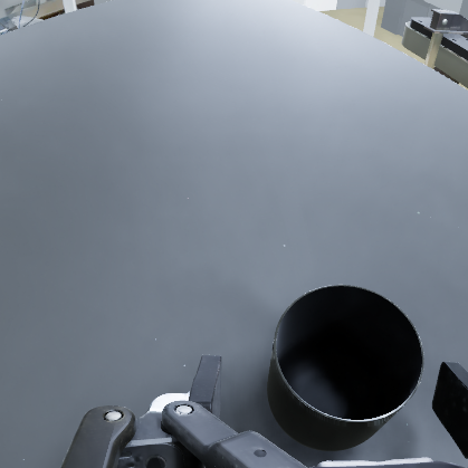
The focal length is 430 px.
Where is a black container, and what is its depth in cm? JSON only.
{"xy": [344, 350], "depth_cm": 18.3}
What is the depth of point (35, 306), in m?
0.206
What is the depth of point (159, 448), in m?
0.105
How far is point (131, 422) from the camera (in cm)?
10.2
